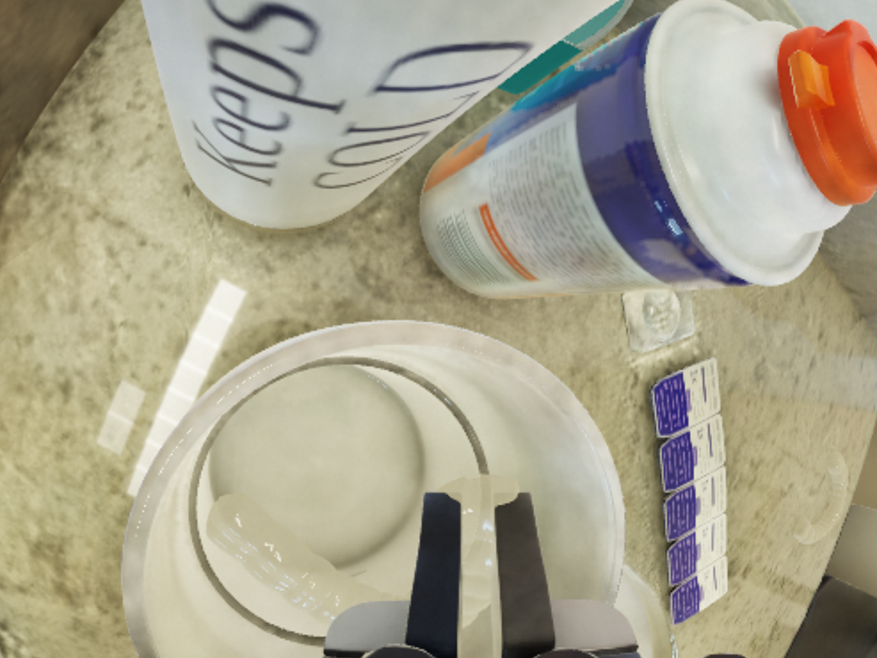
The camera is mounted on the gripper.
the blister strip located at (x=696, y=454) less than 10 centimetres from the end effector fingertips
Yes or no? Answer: no
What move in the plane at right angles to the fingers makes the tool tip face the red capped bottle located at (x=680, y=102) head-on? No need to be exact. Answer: right 4 centimetres and up 8 centimetres
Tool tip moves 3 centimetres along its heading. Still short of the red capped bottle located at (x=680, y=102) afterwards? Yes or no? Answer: no
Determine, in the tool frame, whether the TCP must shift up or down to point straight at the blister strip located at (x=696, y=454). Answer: down
